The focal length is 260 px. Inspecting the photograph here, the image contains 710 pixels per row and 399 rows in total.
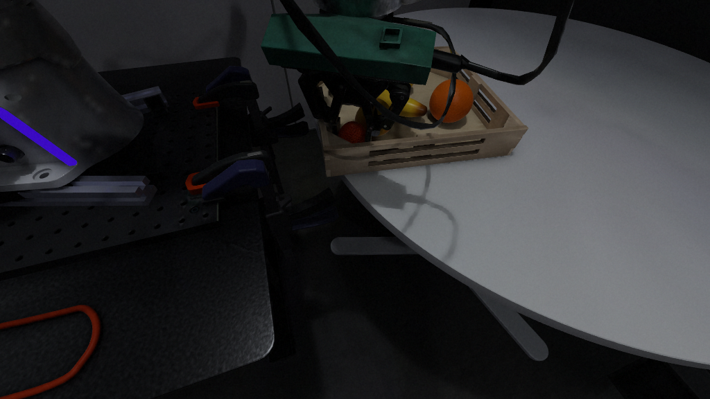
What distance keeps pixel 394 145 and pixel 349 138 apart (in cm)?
6.5

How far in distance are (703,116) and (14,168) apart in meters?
1.086

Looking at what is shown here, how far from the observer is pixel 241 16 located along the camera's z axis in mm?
1056

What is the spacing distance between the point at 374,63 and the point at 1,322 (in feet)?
1.328

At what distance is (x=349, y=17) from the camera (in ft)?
0.722

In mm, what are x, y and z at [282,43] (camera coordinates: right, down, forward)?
(-56, -121, 198)

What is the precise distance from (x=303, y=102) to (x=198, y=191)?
125.1 centimetres

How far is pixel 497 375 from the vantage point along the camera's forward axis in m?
0.855

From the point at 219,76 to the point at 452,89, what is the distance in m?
0.379

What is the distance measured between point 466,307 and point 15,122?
3.821 feet

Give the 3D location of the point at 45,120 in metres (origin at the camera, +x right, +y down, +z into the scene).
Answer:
(-0.311, -0.079, 0.256)

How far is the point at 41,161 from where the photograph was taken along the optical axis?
280 millimetres

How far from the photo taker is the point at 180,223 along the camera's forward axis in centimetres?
28.9

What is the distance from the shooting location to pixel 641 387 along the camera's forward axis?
845mm

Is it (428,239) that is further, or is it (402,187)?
(402,187)

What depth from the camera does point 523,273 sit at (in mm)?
297

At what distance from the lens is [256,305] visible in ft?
0.817

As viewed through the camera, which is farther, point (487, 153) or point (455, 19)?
point (455, 19)

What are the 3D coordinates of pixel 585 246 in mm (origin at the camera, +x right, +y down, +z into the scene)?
(288, 59, 320)

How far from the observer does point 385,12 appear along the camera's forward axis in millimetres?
225

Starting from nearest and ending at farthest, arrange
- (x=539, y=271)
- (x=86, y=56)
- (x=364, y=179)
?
(x=539, y=271) < (x=364, y=179) < (x=86, y=56)

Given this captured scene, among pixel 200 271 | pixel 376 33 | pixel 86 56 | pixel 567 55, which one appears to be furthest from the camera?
pixel 86 56

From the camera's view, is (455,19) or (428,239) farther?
(455,19)
